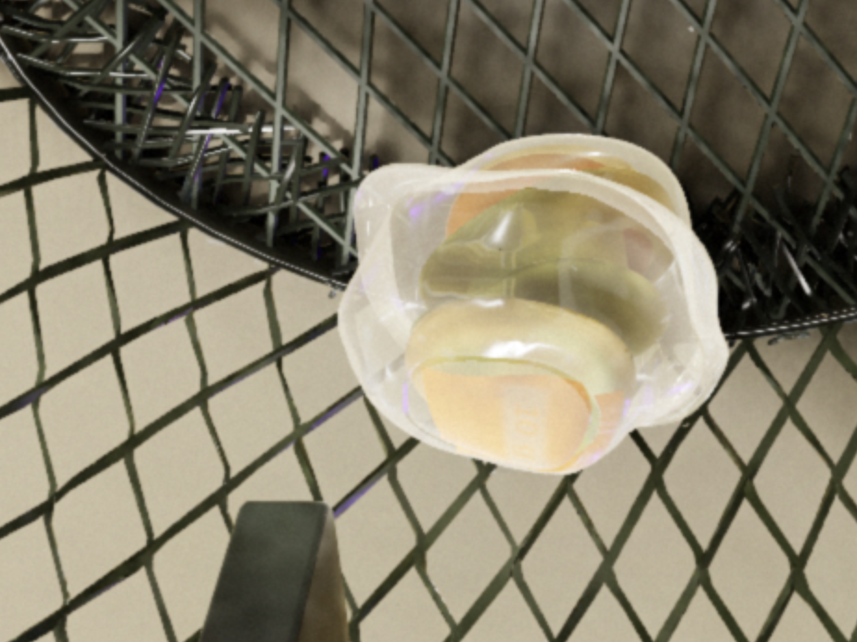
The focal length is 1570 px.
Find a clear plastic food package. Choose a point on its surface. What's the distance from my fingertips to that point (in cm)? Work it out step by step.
Where the fingertips would meet: pixel (626, 563), depth ≈ 13.5 cm
Clear plastic food package: pixel (605, 307), depth ≈ 15.3 cm
Forward = object depth − fingertip depth = 15.3 − 13.5 = 1.8 cm
Right of the fingertips ≈ -0.2 cm
Down from the fingertips ≈ -2.1 cm
Straight-line distance = √(forward² + right² + down²) = √(1.8² + (-0.2)² + (-2.1)²) = 2.8 cm
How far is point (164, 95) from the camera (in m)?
0.174
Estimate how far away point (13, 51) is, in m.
0.167
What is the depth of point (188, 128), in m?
0.171
